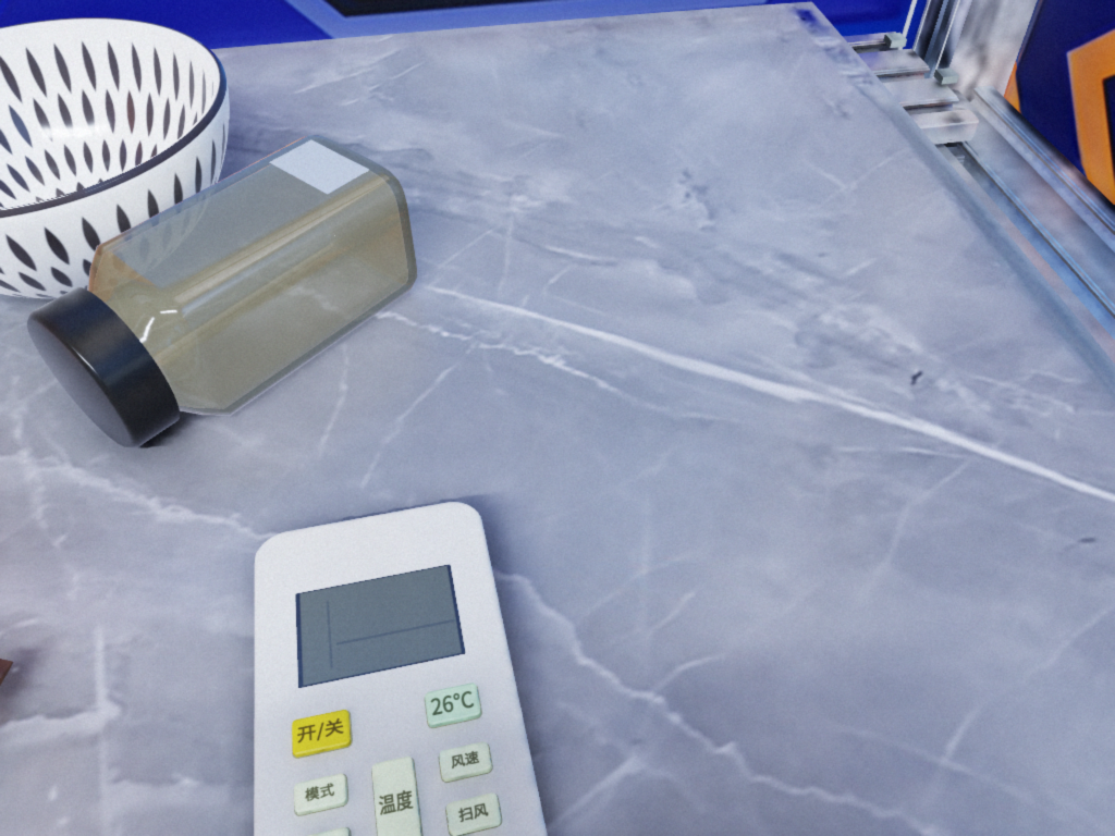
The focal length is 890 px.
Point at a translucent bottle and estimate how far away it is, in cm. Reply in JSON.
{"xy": [218, 284], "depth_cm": 23.0}
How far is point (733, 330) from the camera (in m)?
0.282
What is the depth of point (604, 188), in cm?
33.5
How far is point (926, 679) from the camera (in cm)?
20.3
